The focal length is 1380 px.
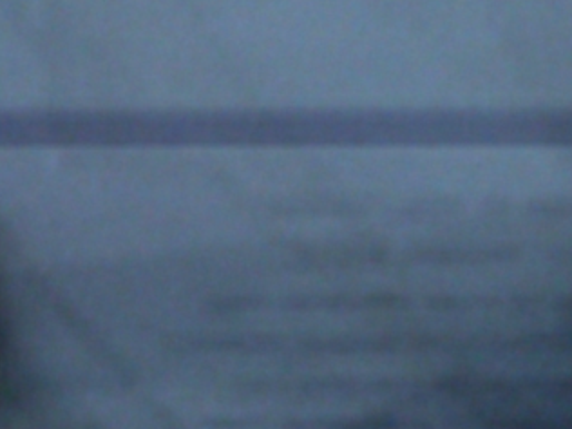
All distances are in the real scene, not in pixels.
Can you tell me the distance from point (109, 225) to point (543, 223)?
0.027 m

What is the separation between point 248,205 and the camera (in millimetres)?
85

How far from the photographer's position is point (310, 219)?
0.086 metres

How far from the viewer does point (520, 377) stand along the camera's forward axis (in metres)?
0.095

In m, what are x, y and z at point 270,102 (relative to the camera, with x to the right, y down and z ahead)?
(-0.001, -0.006, 0.080)

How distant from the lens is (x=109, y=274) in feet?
0.292

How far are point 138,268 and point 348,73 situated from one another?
0.020 m

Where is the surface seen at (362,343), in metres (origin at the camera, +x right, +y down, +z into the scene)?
(0.005, 0.009, 0.093)

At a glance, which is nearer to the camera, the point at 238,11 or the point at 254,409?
the point at 238,11

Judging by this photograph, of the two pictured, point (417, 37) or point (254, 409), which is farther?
point (254, 409)

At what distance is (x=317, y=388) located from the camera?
0.096 meters

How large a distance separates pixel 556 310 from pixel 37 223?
0.034 meters

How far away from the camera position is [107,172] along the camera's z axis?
8.4 centimetres

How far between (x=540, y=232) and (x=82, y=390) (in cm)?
3.3

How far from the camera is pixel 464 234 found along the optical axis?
0.086 metres

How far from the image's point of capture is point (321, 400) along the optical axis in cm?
9.6

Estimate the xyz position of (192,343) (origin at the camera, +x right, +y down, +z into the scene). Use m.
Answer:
(-0.006, 0.009, 0.093)

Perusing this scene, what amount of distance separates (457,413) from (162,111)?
0.032m

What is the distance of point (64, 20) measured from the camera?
0.077 m
